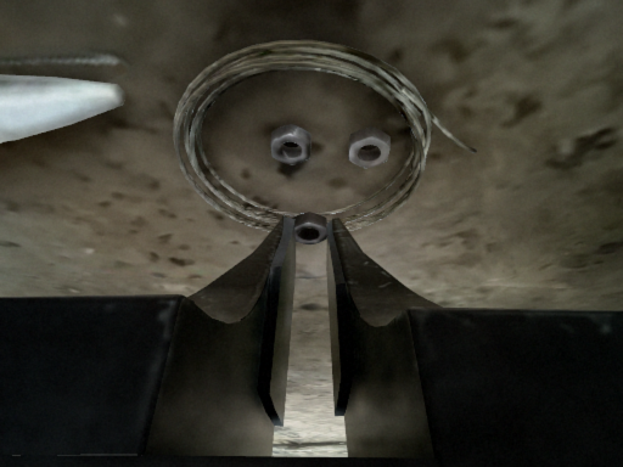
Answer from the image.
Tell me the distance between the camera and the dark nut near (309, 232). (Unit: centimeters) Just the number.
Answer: 15.3
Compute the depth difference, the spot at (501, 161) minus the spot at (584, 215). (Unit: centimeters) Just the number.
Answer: -2.5
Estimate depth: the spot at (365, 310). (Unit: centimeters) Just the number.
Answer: 7.0
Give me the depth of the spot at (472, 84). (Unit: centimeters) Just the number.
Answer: 12.1
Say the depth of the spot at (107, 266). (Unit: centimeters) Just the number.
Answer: 22.9
